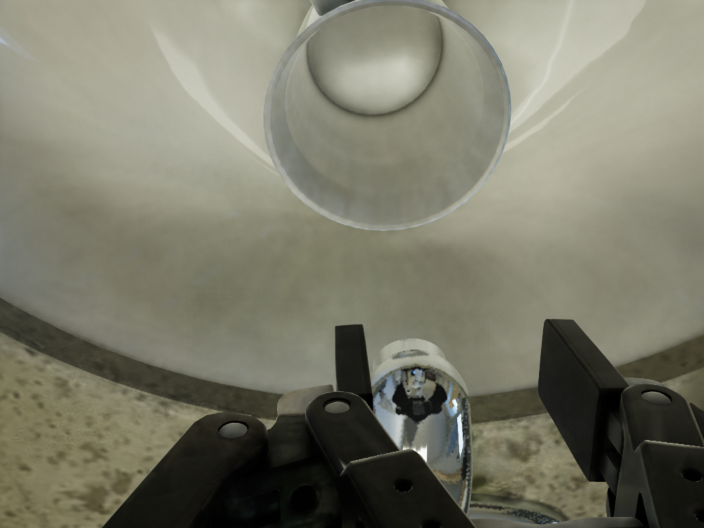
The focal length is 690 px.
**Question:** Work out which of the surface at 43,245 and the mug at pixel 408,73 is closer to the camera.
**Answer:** surface at 43,245

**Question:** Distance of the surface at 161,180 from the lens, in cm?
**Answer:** 35.5

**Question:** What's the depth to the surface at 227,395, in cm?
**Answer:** 28.4

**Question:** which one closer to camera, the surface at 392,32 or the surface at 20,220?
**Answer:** surface at 20,220

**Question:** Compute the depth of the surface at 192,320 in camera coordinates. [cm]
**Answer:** 30.9

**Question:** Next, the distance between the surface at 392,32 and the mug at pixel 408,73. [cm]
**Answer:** 2.2

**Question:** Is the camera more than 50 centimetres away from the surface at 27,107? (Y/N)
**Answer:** N

